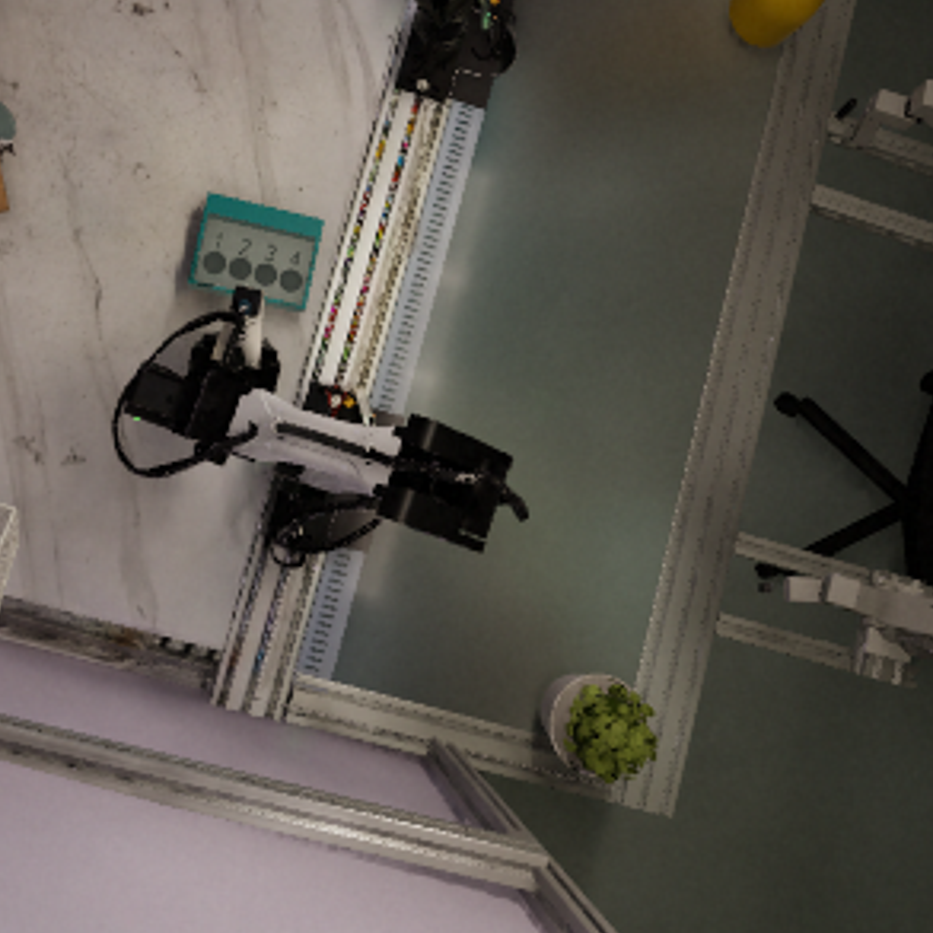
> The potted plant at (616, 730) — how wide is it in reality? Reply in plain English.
Around 0.125 m across.
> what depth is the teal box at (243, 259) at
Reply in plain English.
Looks like 1.114 m.
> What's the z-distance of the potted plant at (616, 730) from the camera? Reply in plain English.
Estimated at 1.003 m.
